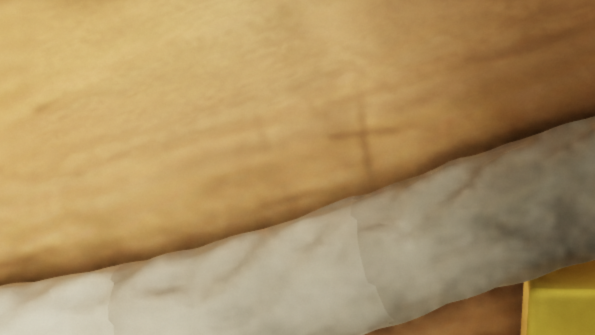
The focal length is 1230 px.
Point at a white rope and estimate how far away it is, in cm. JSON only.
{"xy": [474, 220], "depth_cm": 15.7}
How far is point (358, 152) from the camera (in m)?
0.17
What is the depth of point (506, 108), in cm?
16.8
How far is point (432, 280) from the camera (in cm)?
15.8
